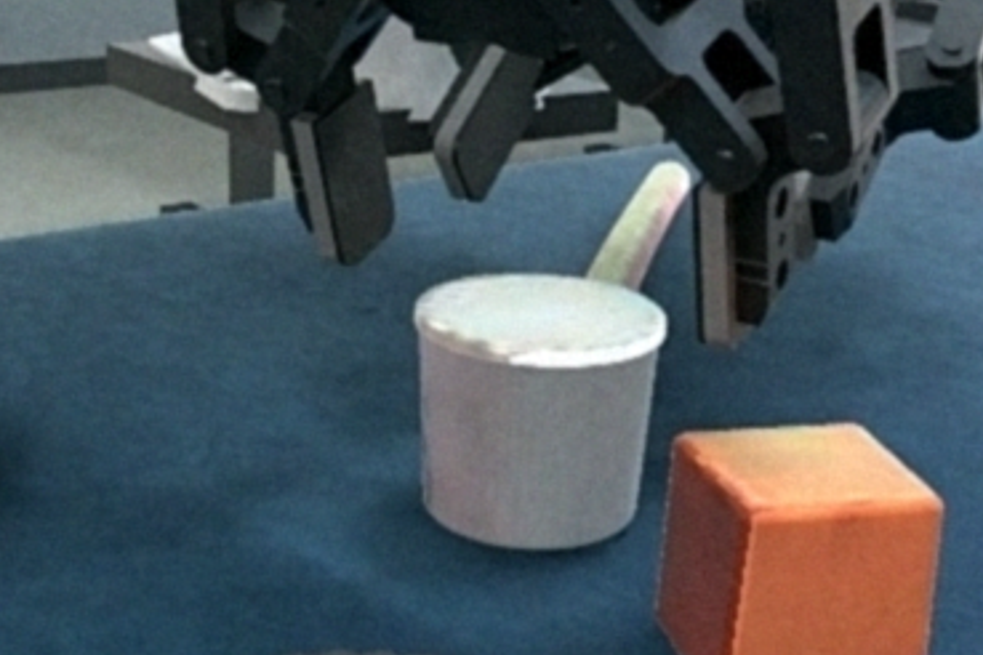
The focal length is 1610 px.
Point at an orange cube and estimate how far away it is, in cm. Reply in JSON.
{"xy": [816, 613], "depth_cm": 28.6}
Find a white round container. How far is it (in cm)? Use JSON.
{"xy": [491, 477], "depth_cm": 34.3}
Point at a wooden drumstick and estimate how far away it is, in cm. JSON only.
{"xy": [661, 187], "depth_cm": 60.0}
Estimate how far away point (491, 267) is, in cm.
54.9
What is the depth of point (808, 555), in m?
0.281
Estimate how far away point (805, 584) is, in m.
0.283
